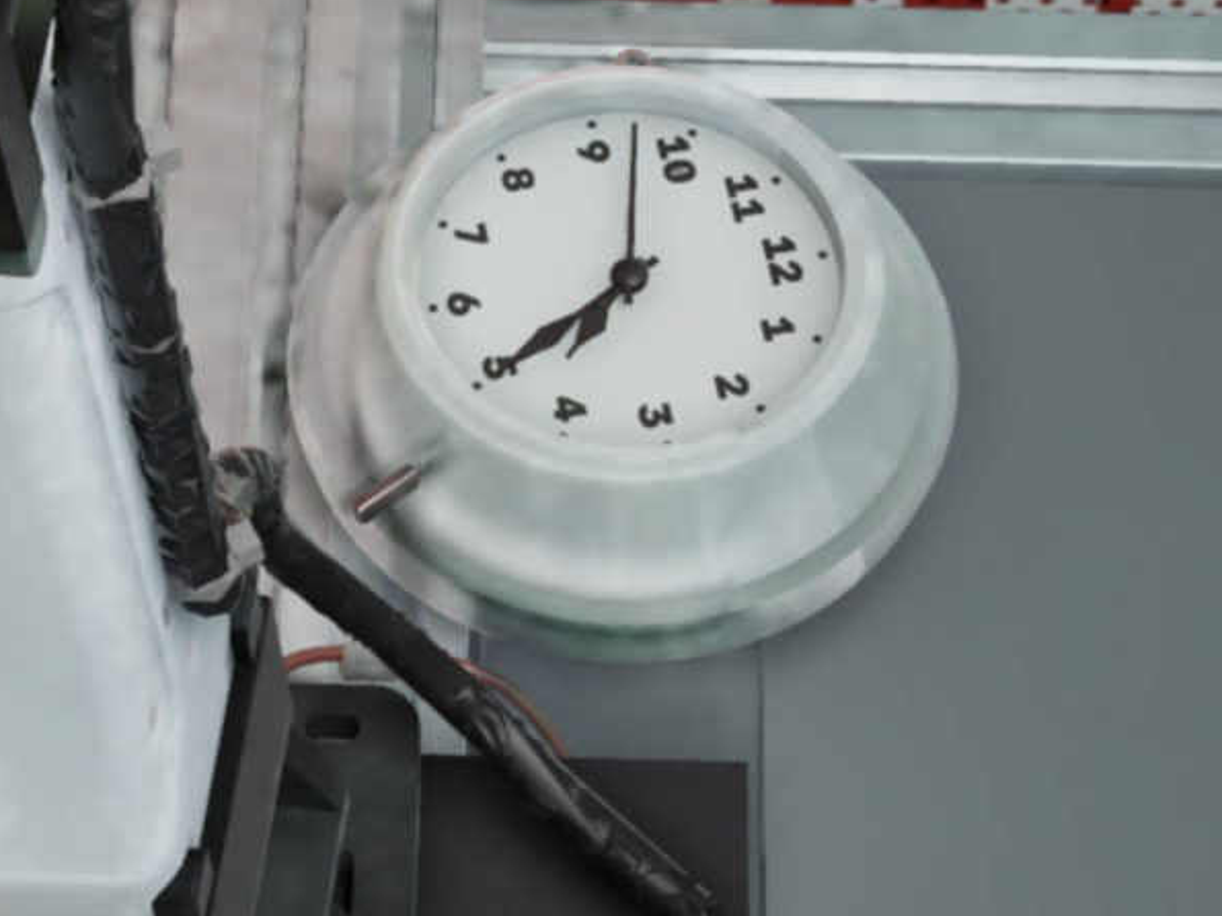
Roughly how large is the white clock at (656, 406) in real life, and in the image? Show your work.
Real span ≈ 13.1 cm
Endpoints: (400, 149), (843, 593)
Span in pixels = sqrt((843 - 400)^2 + (593 - 149)^2) = 627 px
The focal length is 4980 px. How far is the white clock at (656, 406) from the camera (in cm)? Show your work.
Depth = focal length * real span / span in pixels = 4980 * 13.1 / 627 = 104.0 cm
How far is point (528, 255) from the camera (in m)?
1.036
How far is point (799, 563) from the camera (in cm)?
102.4
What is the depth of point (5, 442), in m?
0.705
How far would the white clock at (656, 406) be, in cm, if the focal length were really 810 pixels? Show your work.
Depth = focal length * real span / span in pixels = 810 * 13.1 / 627 = 16.9 cm
